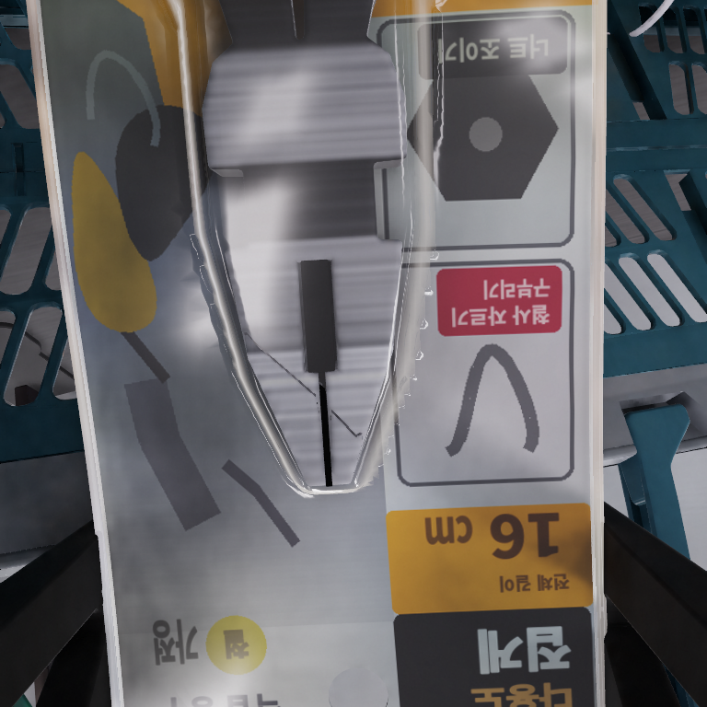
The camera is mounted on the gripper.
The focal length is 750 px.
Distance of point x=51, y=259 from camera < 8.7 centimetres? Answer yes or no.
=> no
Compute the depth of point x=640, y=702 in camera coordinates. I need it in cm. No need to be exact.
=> approx. 10 centimetres
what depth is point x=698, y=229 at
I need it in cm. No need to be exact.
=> approx. 20 centimetres
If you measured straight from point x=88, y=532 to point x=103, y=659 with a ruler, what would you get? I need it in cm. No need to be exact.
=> approx. 2 centimetres
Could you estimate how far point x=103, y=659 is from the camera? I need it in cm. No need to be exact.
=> approx. 10 centimetres
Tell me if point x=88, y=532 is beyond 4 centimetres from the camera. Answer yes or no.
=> yes
